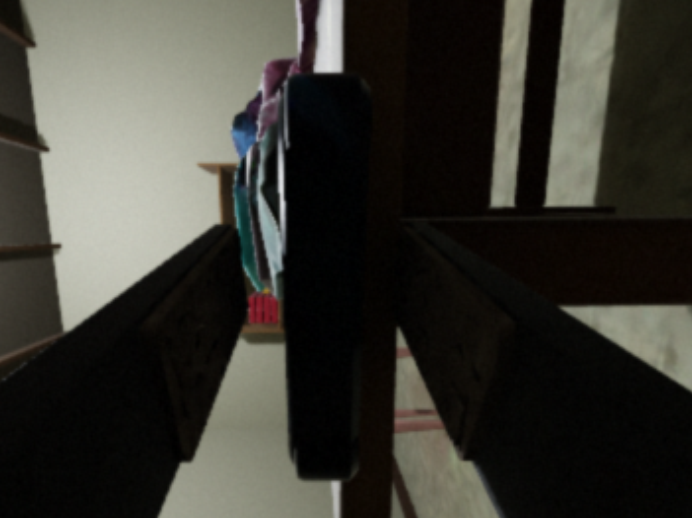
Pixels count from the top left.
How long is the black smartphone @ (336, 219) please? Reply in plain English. My estimate is 7 cm.
